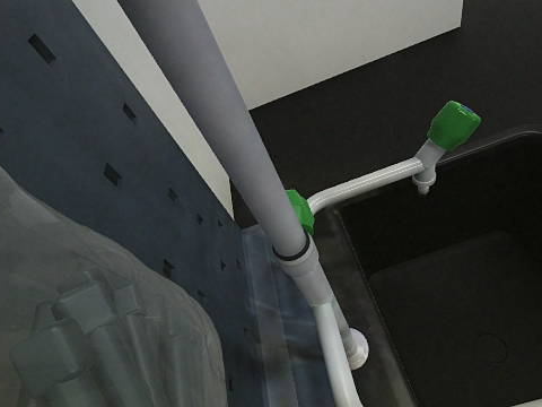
Operator: distance pixel [9, 86] and pixel [538, 332]
(Unit: cm)
Robot: 89.0 cm
Operator: If I'm looking through this camera, how far away is pixel [9, 86]? (Unit: cm)
Robot: 19.3 cm
Operator: Give me the range from the camera to pixel [337, 389]. (Unit: cm)
Robot: 24.1 cm
Operator: whats closer to the camera pixel [150, 165] or pixel [510, 222]
Robot: pixel [150, 165]
Operator: How far into the scene is pixel [538, 332], counting from the camera? (Unit: cm)
Robot: 61.6 cm
Operator: What is the depth value of pixel [492, 369]? (Unit: cm)
Robot: 61.0 cm
Operator: Using depth, how far is pixel [510, 222] from pixel [529, 305]? (Unit: cm)
Robot: 19.7 cm
